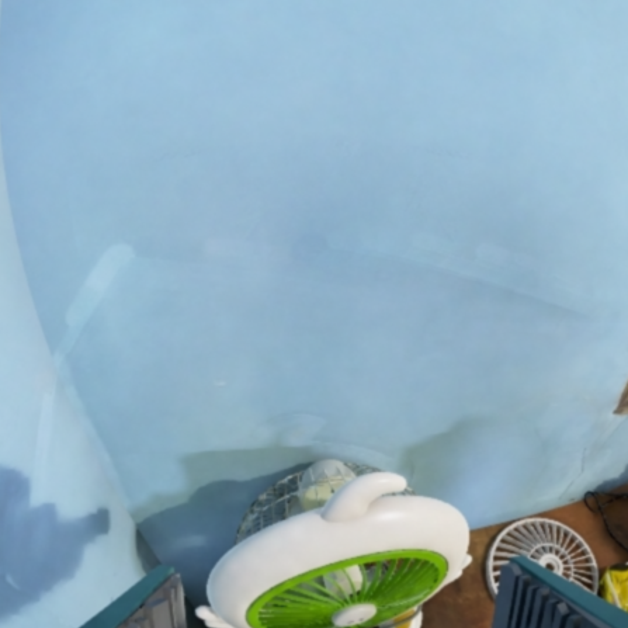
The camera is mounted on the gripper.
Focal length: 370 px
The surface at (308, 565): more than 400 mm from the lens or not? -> no
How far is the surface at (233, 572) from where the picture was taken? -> 212 mm
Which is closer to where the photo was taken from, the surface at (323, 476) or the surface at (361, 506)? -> the surface at (361, 506)
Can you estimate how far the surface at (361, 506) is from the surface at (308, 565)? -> 57 mm
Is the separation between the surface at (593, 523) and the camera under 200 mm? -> no
